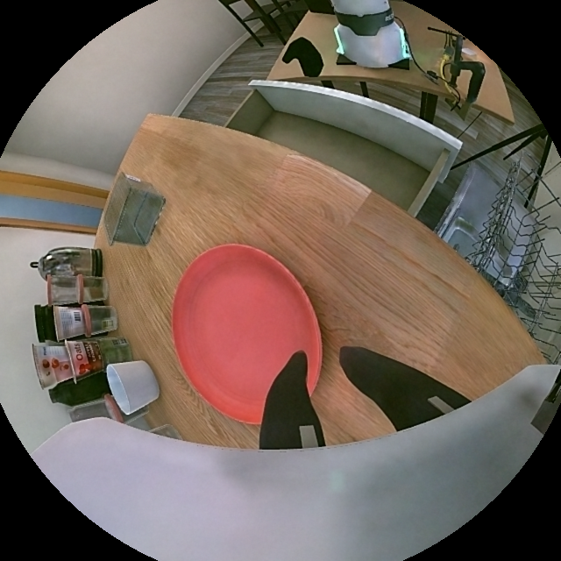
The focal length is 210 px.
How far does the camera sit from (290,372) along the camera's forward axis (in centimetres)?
9.8

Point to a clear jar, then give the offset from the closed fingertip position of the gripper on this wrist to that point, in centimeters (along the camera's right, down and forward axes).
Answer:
(107, 316), offset (-45.0, 3.0, 24.3)

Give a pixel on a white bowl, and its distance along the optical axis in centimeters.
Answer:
(137, 377), 29.3 centimeters

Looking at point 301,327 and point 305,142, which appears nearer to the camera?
point 301,327

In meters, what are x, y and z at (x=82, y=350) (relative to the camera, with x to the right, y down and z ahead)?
(-0.398, 0.140, 0.274)

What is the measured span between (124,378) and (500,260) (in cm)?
119.2

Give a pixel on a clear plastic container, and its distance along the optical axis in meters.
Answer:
[119,222], 0.250 meters

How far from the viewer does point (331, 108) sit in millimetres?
297

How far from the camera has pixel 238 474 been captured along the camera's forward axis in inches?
1.25

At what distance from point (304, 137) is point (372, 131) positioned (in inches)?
6.23

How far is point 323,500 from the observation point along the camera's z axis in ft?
0.079

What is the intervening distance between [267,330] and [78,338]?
57.3 cm

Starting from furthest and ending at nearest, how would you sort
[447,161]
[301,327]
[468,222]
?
[468,222], [447,161], [301,327]

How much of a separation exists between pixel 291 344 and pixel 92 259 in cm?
62.7

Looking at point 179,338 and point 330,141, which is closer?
point 179,338

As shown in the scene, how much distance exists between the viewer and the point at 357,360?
0.381 feet

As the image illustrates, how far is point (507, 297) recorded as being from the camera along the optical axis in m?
0.276

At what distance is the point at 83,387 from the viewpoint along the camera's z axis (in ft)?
0.921

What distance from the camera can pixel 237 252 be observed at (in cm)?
20.9

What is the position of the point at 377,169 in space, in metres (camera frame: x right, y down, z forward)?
(0.182, -0.208, 0.329)
